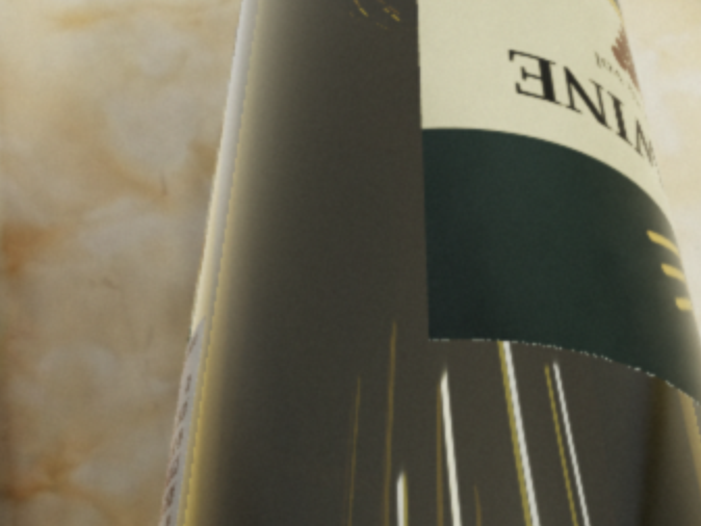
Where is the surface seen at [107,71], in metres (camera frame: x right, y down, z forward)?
(-0.069, -0.055, 0.285)

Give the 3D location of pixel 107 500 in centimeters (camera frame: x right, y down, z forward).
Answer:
(-5.7, 5.5, 24.1)

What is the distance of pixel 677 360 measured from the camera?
0.122m

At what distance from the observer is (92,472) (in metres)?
0.243

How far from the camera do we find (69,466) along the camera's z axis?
0.242 meters

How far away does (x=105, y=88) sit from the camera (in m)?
0.283

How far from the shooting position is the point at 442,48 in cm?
14.0

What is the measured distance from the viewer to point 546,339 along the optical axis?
0.112 meters

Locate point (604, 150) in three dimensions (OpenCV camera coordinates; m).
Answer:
(0.035, -0.015, 0.137)

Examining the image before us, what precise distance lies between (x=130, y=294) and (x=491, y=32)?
0.146 metres

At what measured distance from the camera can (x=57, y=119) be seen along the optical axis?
0.277 m

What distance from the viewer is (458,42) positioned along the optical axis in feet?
0.464

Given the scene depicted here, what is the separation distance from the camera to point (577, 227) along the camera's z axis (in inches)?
4.90
